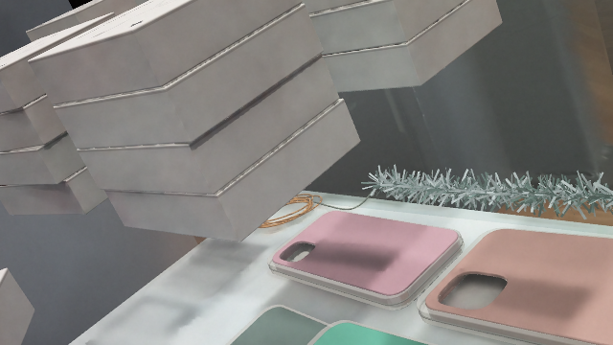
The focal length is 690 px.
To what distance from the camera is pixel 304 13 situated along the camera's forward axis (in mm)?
247

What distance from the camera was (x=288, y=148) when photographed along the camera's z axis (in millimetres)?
243

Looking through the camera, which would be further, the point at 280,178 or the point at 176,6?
the point at 280,178

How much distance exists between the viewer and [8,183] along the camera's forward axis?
13.96 inches

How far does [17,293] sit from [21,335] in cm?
1.7

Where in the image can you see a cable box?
[223,218]

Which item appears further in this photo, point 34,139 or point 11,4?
point 11,4

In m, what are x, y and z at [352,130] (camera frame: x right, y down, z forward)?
(0.018, -0.016, 0.264)

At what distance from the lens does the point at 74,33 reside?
32.3cm

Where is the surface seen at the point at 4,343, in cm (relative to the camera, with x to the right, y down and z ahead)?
(-9.4, 5.3, 21.5)

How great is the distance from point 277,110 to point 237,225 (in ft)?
0.14

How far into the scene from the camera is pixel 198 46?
217 millimetres

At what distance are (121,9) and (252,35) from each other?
0.30 meters

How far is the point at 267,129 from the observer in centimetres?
23.7

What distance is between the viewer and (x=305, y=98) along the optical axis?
0.817 ft

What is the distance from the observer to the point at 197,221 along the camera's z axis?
0.791ft

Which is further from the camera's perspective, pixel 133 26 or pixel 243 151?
pixel 243 151

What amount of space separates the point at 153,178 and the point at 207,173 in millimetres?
32
